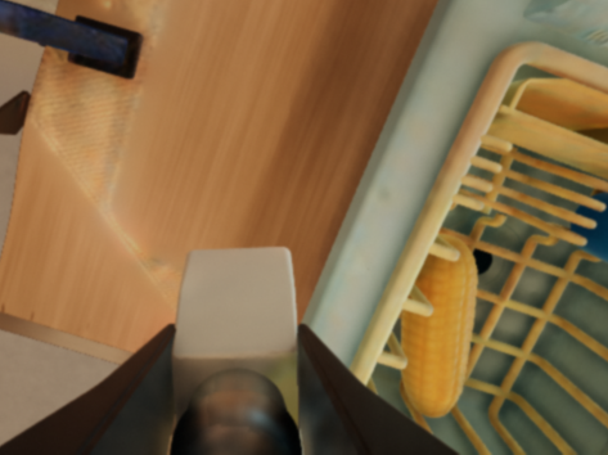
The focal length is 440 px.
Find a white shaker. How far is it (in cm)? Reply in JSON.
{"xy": [250, 408], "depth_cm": 8.0}
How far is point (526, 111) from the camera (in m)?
0.192
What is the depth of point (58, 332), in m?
0.287
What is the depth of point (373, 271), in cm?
17.6
